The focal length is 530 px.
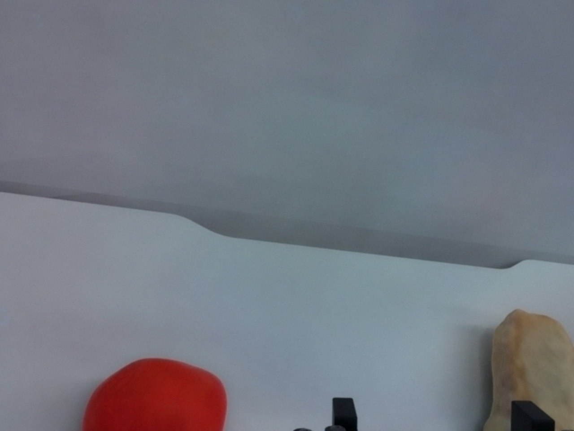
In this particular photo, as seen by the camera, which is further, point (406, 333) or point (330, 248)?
point (330, 248)

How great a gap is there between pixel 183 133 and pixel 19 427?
253 mm

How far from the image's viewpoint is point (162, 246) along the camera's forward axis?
0.47m

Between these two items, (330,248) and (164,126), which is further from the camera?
(330,248)

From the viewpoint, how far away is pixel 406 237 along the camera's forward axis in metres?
0.57

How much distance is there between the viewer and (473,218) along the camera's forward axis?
569 millimetres

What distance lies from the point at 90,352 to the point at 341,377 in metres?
0.19

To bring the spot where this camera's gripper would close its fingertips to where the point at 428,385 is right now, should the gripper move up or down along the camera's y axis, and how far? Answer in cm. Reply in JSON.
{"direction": "down", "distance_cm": 6.2}

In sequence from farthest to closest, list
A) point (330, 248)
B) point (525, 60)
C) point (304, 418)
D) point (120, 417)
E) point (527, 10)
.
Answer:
1. point (330, 248)
2. point (525, 60)
3. point (527, 10)
4. point (304, 418)
5. point (120, 417)

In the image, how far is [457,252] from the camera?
1.968 ft

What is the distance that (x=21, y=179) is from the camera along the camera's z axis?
466mm

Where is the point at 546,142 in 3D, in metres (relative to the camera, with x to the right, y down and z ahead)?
(0.254, -0.071, 0.518)

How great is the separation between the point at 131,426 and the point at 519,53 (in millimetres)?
415

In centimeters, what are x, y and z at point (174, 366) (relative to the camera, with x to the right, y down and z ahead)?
(-6.6, 8.8, 30.8)

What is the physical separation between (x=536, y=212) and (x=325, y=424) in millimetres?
350

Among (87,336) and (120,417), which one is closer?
(120,417)

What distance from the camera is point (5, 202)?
1.515 feet

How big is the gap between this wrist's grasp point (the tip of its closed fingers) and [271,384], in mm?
215

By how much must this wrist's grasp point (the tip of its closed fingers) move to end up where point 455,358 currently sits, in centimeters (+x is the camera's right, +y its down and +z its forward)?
(9.5, 4.9, 27.2)

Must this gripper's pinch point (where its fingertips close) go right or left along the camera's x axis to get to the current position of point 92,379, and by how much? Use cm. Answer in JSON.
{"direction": "left", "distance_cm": 18.3}

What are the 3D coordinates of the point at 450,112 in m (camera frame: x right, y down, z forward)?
(0.149, -0.094, 0.481)

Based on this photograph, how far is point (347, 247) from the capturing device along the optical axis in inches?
22.52

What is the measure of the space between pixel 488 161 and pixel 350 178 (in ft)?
0.46

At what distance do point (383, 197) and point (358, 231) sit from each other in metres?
0.05

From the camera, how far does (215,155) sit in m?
0.48

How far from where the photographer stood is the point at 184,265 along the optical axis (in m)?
0.46

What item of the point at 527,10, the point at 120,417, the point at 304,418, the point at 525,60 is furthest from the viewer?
the point at 525,60
